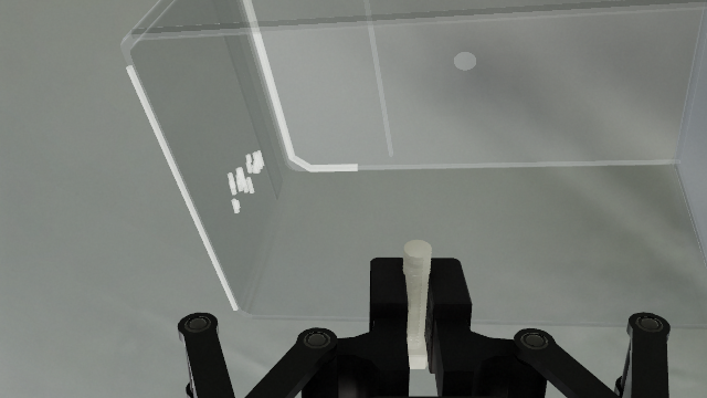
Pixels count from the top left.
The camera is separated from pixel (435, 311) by one hundred fifty-six millimetres.
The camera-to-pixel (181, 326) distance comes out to one hundred forty-nine millimetres.
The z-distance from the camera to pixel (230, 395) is one hundred thirty-two millimetres.
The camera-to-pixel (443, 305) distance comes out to one hundred fifty-five millimetres.
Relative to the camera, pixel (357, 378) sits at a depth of one hundred forty-nine millimetres.
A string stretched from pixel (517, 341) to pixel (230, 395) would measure fifty-three millimetres.
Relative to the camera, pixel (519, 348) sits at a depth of one hundred forty-three millimetres.
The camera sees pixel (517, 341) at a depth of one hundred forty-five millimetres.
